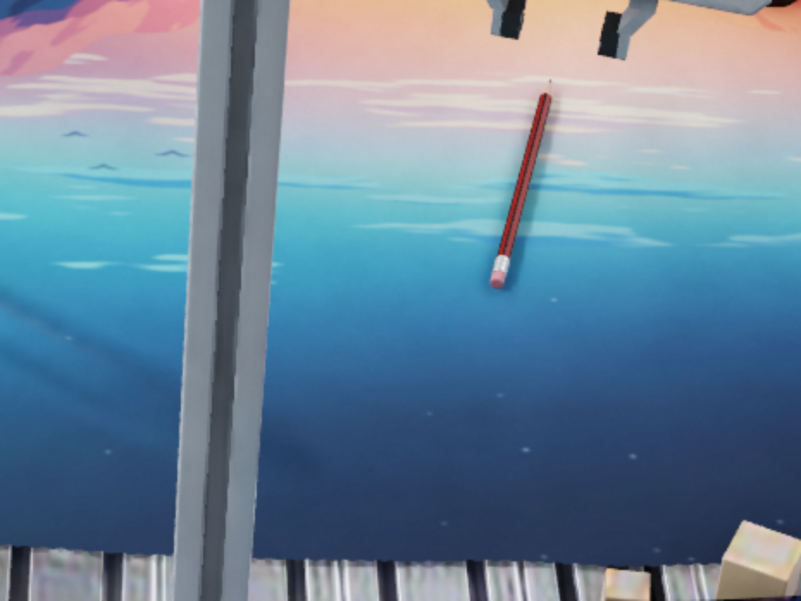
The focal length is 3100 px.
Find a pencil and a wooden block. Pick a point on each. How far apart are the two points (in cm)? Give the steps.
Pencil: at (509, 235), depth ≈ 155.5 cm
Wooden block: at (763, 563), depth ≈ 135.3 cm
Difference across the image ≈ 18.3 cm
Depth difference = 155.5 - 135.3 = 20.2 cm
Straight-line distance = √(difference across the image² + depth difference²) = √(18.3² + 20.2²) = 27.3 cm
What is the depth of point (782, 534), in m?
1.369
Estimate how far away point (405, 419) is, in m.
1.447
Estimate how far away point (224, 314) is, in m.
1.109
